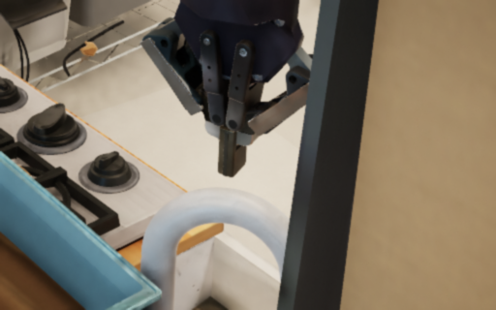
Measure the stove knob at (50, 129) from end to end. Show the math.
Real size ≈ 4.4 cm
Endpoints: (29, 141), (72, 118)
Apparent size = √((72 - 29)² + (141 - 118)²) = 49 px
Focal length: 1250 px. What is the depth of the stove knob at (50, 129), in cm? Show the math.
Depth = focal length · real size / apparent size = 1250 · 4.4 / 49 = 112.2 cm
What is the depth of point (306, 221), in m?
0.489
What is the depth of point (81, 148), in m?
1.086
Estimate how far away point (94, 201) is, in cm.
100.3
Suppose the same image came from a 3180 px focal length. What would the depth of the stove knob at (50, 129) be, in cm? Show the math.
Depth = focal length · real size / apparent size = 3180 · 4.4 / 49 = 285.6 cm
